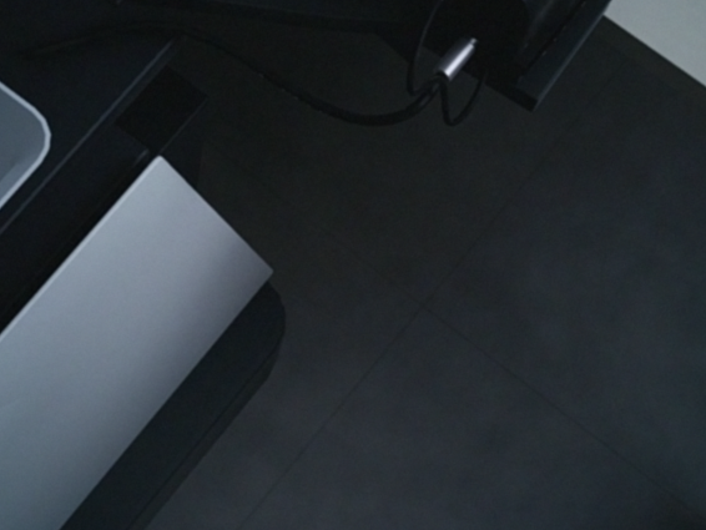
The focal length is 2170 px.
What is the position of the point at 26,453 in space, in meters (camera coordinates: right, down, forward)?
(-0.234, 0.135, 1.557)

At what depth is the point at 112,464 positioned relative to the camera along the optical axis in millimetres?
1915

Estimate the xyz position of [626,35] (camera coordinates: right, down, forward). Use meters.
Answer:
(0.179, -0.150, 1.418)

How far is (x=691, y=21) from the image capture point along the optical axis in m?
1.424

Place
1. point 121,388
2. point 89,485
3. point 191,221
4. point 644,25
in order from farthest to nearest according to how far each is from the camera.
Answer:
point 89,485 > point 121,388 > point 191,221 > point 644,25

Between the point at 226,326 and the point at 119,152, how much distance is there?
626 mm

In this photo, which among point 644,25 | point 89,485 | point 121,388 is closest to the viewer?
point 644,25

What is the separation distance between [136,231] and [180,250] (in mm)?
162

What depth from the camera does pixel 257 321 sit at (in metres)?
1.982

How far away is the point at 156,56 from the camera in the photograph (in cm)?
135.9

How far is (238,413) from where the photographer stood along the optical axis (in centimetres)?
204.0

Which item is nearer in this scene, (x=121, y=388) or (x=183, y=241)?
(x=183, y=241)

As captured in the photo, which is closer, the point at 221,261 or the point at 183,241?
the point at 183,241

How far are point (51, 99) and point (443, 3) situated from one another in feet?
0.815

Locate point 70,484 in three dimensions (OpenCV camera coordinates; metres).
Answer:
(-0.234, 0.182, 1.794)

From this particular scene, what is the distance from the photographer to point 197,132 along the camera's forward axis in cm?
168.3

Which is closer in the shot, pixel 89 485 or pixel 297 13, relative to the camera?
pixel 297 13

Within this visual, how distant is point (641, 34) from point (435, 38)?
0.477 ft

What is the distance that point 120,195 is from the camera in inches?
53.64

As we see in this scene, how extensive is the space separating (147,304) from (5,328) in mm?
314

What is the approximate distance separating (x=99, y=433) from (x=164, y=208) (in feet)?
1.239

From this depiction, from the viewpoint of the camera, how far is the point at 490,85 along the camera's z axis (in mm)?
1373

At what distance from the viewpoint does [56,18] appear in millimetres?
1360
